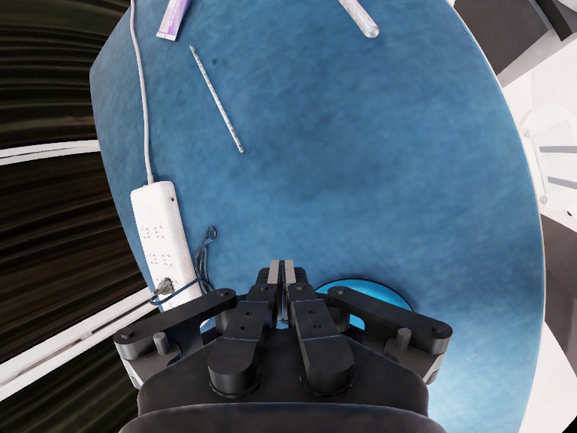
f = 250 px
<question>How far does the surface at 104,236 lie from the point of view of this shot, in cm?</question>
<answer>55.1 cm from the camera.</answer>
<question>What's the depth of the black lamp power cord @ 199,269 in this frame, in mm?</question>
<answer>Close to 334 mm.</answer>
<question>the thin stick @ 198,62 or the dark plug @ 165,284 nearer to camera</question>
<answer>It looks like the thin stick is nearer.</answer>
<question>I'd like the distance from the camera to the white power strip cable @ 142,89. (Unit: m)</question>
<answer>Around 0.316 m.</answer>
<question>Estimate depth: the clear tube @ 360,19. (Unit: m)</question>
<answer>0.172 m or so.</answer>
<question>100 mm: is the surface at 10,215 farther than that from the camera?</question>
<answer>yes</answer>
